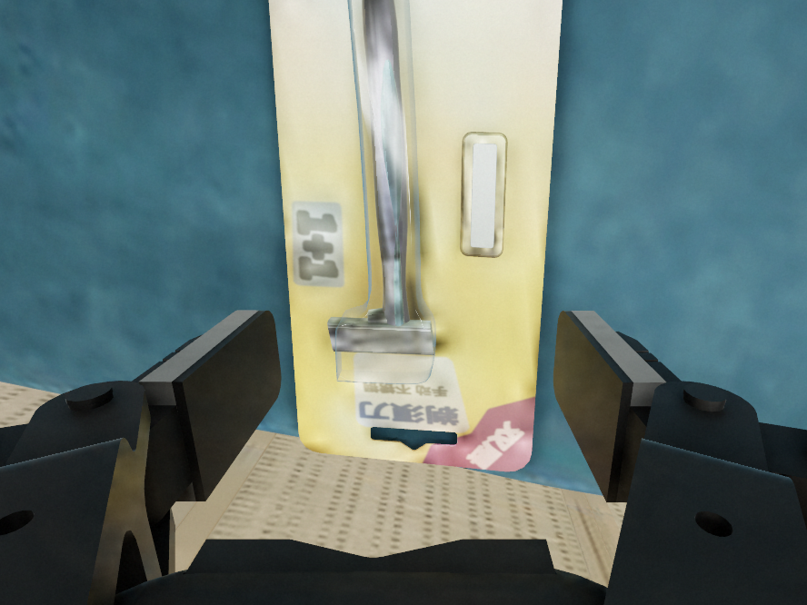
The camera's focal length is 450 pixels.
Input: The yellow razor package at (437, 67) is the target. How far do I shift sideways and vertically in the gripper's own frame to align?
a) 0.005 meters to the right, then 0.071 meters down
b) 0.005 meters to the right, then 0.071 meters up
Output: b)
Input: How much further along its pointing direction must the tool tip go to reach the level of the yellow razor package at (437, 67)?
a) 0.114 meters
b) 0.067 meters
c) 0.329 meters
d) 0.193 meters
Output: b)
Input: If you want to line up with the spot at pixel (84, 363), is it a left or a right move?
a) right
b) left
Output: b)
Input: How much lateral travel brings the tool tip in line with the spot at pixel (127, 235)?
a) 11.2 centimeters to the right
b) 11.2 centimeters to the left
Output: b)
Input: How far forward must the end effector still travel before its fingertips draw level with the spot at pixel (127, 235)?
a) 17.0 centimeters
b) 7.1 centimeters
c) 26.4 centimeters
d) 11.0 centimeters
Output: b)
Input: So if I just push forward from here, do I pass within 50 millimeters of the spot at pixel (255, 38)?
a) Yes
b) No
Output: b)
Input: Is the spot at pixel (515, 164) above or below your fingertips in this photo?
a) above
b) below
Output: a)
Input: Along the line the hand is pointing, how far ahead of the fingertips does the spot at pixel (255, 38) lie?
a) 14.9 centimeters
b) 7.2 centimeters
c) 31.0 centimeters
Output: b)
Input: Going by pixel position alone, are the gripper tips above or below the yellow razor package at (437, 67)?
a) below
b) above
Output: a)
